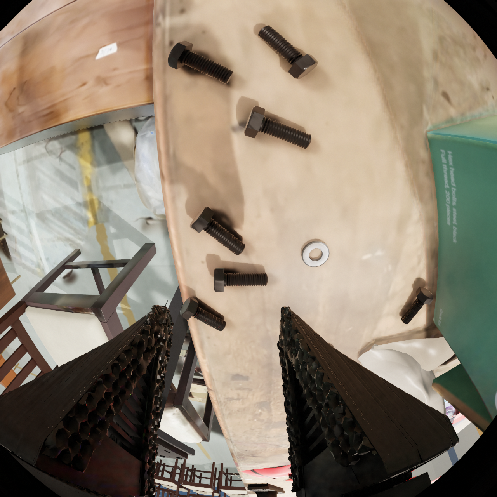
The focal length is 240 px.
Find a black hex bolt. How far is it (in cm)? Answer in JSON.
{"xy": [237, 278], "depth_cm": 13.4}
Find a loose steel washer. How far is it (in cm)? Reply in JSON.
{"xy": [311, 263], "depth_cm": 13.6}
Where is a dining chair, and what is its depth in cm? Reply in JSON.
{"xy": [77, 317], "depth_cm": 57.5}
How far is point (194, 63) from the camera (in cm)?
8.5
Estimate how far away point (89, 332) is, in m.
0.58
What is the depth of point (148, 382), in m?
0.07
